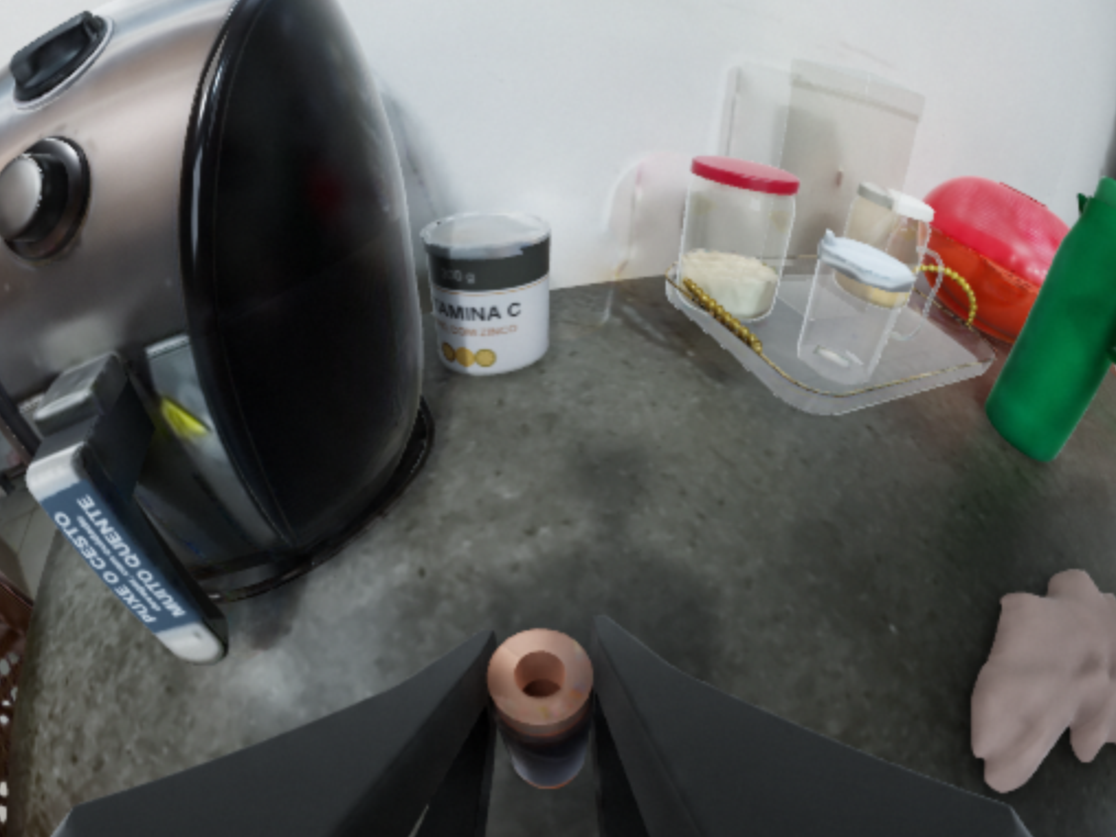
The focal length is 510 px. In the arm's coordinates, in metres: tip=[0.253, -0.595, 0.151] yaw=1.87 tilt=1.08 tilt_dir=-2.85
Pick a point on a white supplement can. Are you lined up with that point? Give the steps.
White supplement can: at (464, 295)
Spot straight below the gripper: (549, 783)
Error right in the picture ≈ -0.062 m
Error up in the picture ≈ 0.286 m
Picture right, in the arm's axes = (cos(yaw), sin(yaw)) = (cos(1.87), sin(1.87)) = (-0.295, 0.956)
Picture up, in the arm's axes = (-sin(yaw), cos(yaw)) = (-0.956, -0.295)
Move = error right × picture right + error up × picture up = -0.062 × (-0.295, 0.956) + 0.286 × (-0.956, -0.295) = (-0.255, -0.144) m
Target = tip + move = (0.253, -0.595) + (-0.255, -0.144) = (-0.002, -0.739) m
Length of the move = √((-0.255)² + (-0.144)²) = 0.293 m
Lined up (within 0.02 m)? 0.293 ≥ 0.02, so no
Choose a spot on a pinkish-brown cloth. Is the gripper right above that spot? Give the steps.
Pinkish-brown cloth: at (1079, 653)
Spot straight below the gripper: (549, 783)
Error right in the picture ≈ 0.315 m
Error up in the picture ≈ 0.011 m
Picture right, in the arm's axes = (cos(yaw), sin(yaw)) = (cos(1.87), sin(1.87)) = (-0.295, 0.956)
Picture up, in the arm's axes = (-sin(yaw), cos(yaw)) = (-0.956, -0.295)
Move = error right × picture right + error up × picture up = 0.315 × (-0.295, 0.956) + 0.011 × (-0.956, -0.295) = (-0.103, 0.298) m
Target = tip + move = (0.253, -0.595) + (-0.103, 0.298) = (0.150, -0.297) m
Length of the move = √((-0.103)² + 0.298²) = 0.315 m
Lined up (within 0.02 m)? 0.315 ≥ 0.02, so no
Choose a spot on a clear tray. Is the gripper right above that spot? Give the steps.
Clear tray: at (750, 341)
Spot straight below the gripper: (549, 783)
Error right in the picture ≈ 0.150 m
Error up in the picture ≈ 0.291 m
Picture right, in the arm's axes = (cos(yaw), sin(yaw)) = (cos(1.87), sin(1.87)) = (-0.295, 0.956)
Picture up, in the arm's axes = (-sin(yaw), cos(yaw)) = (-0.956, -0.295)
Move = error right × picture right + error up × picture up = 0.150 × (-0.295, 0.956) + 0.291 × (-0.956, -0.295) = (-0.322, 0.058) m
Target = tip + move = (0.253, -0.595) + (-0.322, 0.058) = (-0.069, -0.537) m
Length of the move = √((-0.322)² + 0.058²) = 0.327 m
Lined up (within 0.02 m)? 0.327 ≥ 0.02, so no
